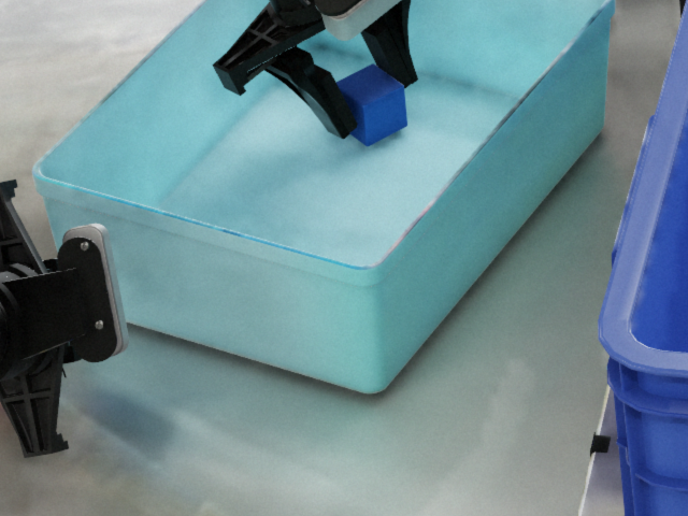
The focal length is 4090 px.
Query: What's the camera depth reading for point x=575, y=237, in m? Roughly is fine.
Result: I'd estimate 2.6 metres.
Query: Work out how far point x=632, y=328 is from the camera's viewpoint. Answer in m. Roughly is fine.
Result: I'd say 1.8 metres.
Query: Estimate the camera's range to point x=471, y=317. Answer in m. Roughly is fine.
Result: 2.5 metres from the camera.
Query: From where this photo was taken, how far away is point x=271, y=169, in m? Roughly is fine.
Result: I'd estimate 2.6 metres.
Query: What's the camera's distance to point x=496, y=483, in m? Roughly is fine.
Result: Its depth is about 2.4 metres.
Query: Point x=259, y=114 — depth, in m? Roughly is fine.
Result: It's roughly 2.7 metres from the lens.
